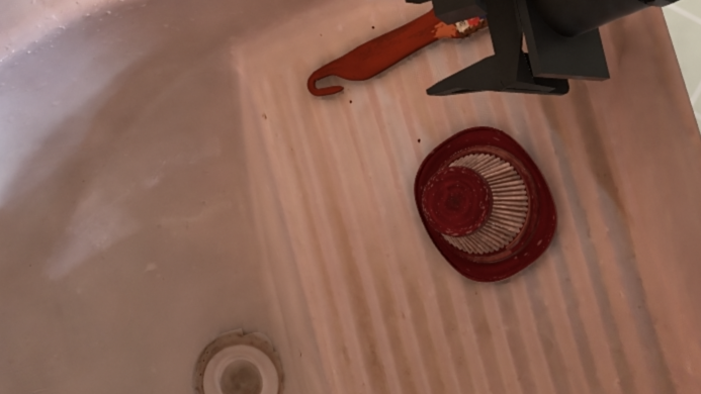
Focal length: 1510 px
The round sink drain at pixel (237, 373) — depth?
~1.266 m
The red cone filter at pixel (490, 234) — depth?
~1.017 m
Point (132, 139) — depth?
~1.203 m
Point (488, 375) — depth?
~1.058 m
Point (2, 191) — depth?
~1.156 m
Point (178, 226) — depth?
~1.245 m
